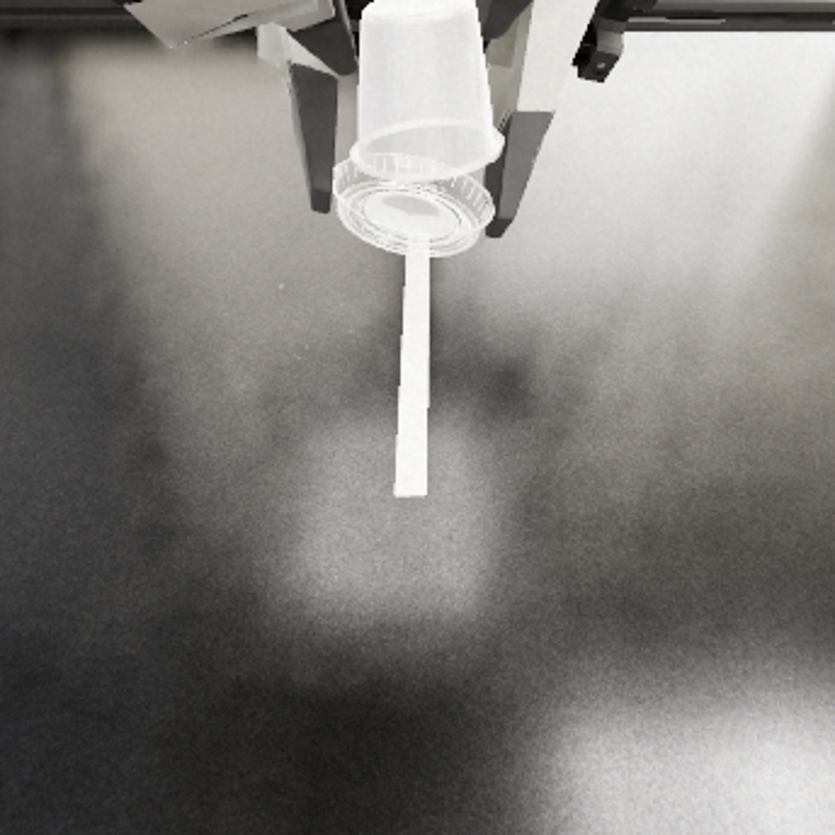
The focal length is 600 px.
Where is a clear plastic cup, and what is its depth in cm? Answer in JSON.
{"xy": [445, 98], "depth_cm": 14.7}
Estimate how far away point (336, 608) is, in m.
0.152
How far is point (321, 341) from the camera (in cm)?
22.2
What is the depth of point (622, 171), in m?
0.310
